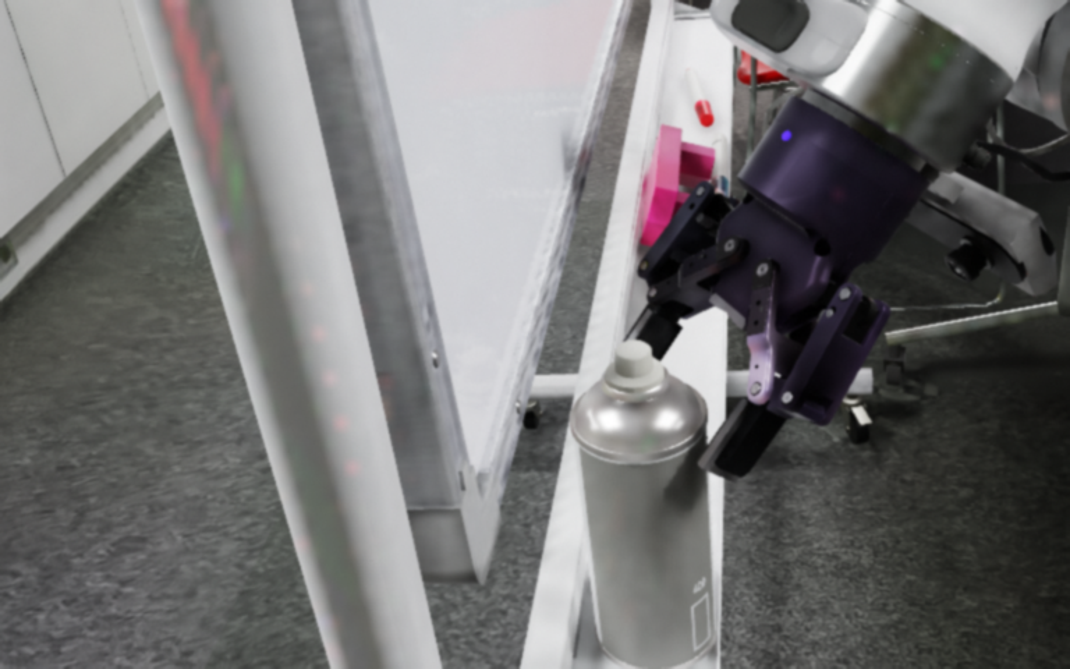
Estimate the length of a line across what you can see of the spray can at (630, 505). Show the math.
True span ≈ 6.2 cm
Endpoints: (582, 507), (710, 502)
Span in the image = sqrt((710 - 582)^2 + (507 - 502)^2) = 128 px
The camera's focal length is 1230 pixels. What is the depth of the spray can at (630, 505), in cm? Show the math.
Depth = focal length * true span / span in the image = 1230 * 6.2 / 128 = 59.6 cm
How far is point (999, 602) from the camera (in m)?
1.520
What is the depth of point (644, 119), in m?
1.184
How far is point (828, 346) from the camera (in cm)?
51.3
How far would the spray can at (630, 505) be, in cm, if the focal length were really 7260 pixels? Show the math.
Depth = focal length * true span / span in the image = 7260 * 6.2 / 128 = 351.7 cm
